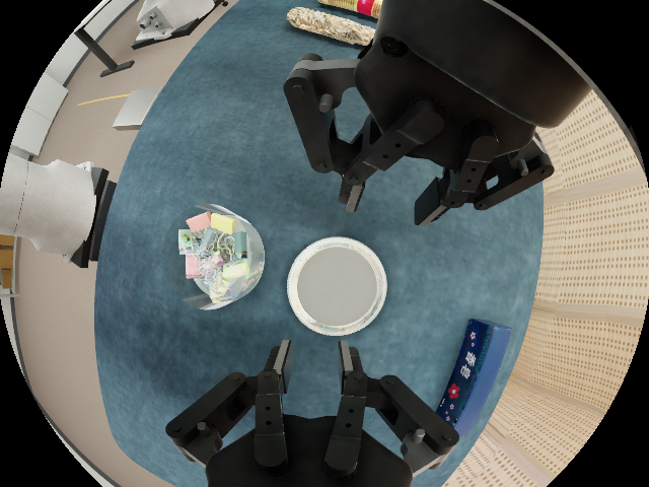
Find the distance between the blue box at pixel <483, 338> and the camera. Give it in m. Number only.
0.203
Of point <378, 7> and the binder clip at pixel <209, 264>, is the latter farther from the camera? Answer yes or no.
No
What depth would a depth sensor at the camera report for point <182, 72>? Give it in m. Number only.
0.261
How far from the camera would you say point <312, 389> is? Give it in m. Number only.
0.233
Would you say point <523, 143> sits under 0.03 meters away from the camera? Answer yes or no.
No
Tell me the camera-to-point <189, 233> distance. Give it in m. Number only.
0.206
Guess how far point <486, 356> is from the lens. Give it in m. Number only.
0.190
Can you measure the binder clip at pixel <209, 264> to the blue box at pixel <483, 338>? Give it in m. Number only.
0.310
